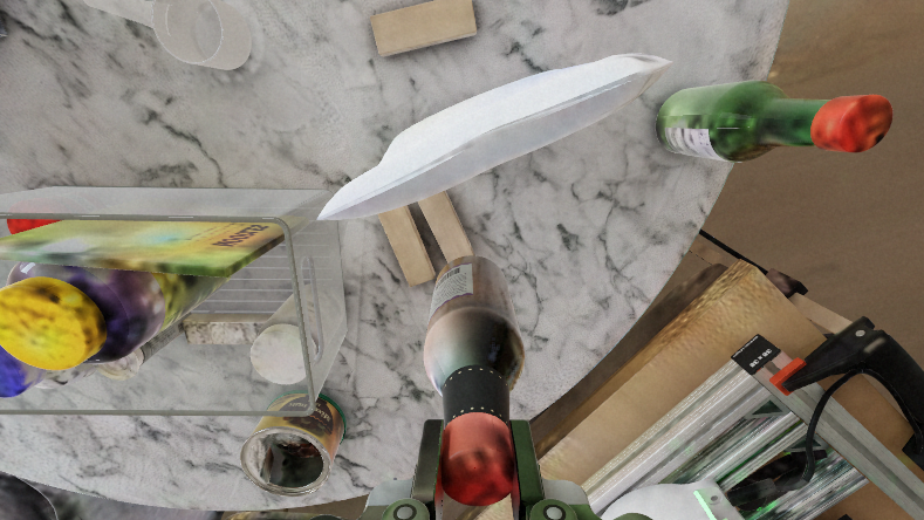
Does the wooden block at 431,24 lie on the left-hand or right-hand side of the gripper?
left
Distance between end-effector fingertips and the red capped bottle at 473,363 in centimeters? Round it. Leave out the unit.
3
how to center the jaws on the white upright slab at 490,127? left or right, up or down, how much
Measure in centimeters. Round it. Leave out the unit. Positive means left and down.
[+0, -10]
How much does the wrist need to advance for the fingertips to be even with the white upright slab at 490,127 in centimeters? Round it. Leave out the unit.
3
